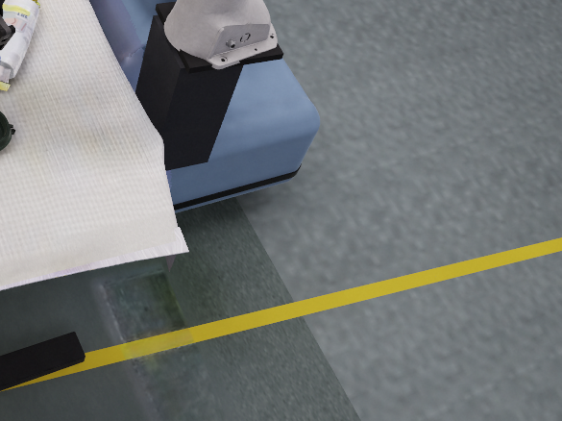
How far away does the surface at (60, 261) sit from the point where this was shot? Answer: 1.27 metres
What's the difference between how far the surface at (236, 34) is and how far the surface at (7, 246) is from the camera? Answer: 0.31 metres
Compute the depth of the surface at (249, 37) in camera coordinates. Answer: 1.60 metres
For this image, is the surface at (239, 15) less than 0.79 metres away from the camera? Yes or no? Answer: No
Please compute the straight-line distance between the surface at (7, 246) and the surface at (48, 84). Answer: 0.34 metres
